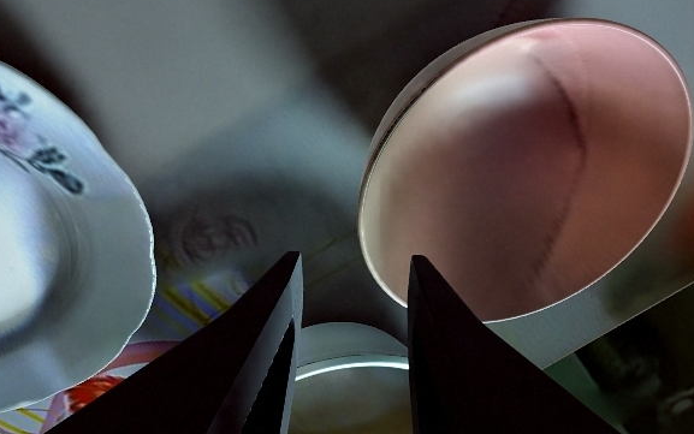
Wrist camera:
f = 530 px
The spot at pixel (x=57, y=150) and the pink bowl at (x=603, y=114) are 18.1 centimeters apart.
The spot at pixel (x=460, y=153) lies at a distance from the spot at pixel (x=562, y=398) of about 15.3 centimeters.
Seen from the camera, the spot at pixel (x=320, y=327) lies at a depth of 23.4 centimeters.
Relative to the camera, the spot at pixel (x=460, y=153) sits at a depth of 20.7 centimeters.
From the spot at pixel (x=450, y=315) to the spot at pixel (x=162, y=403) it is 4.5 centimeters.
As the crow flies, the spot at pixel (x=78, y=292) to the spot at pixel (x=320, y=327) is 9.7 centimeters.
